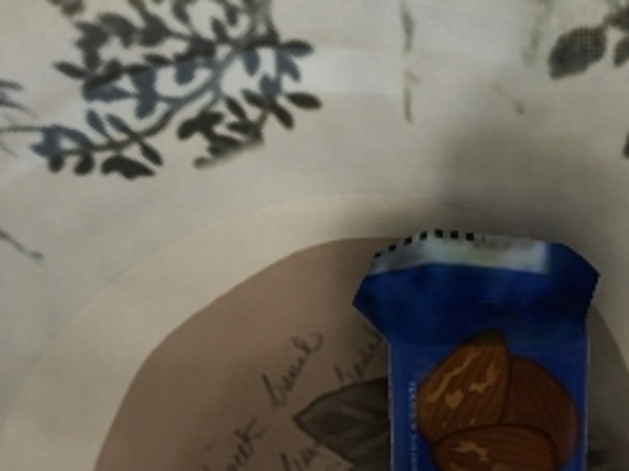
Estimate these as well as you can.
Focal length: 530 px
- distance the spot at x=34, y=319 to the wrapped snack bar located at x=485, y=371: 101 millimeters
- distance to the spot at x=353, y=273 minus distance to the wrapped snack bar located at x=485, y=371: 31 millimeters
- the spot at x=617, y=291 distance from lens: 102 millimeters
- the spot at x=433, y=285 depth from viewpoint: 97 millimeters
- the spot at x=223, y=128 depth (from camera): 117 millimeters
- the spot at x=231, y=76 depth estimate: 109 millimeters
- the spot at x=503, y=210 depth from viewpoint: 106 millimeters
